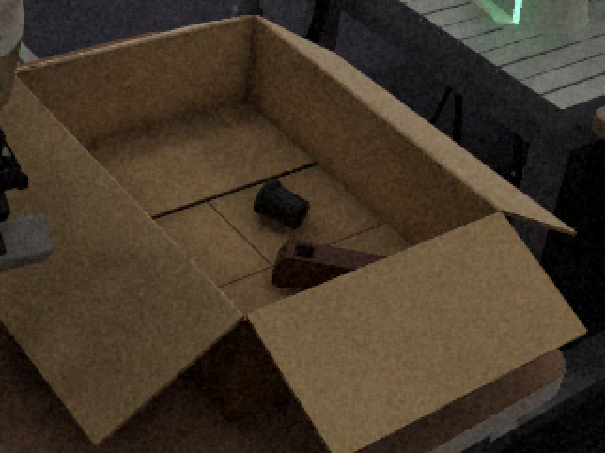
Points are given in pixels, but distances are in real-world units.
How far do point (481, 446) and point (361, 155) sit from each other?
1.01m

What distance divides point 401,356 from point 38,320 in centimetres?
25.7

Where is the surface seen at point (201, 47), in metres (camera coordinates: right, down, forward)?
(-0.093, -0.166, 1.154)

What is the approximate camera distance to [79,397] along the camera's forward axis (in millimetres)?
846

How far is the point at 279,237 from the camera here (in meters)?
1.07

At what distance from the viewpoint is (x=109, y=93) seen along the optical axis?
3.670ft

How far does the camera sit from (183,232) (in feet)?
3.47

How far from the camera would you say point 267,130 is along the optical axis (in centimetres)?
118.8

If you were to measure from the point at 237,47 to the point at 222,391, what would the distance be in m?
0.41

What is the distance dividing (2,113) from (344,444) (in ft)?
1.36

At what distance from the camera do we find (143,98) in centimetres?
114.7

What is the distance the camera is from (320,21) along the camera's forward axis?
1.91 meters

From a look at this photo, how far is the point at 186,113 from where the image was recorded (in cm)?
119.0

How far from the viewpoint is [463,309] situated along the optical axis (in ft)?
2.95

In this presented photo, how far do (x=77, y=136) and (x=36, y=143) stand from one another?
137mm

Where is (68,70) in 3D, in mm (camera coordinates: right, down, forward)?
(-200, -134, 1077)

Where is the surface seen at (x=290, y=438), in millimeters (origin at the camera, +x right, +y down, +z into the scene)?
(-8, 151, 896)
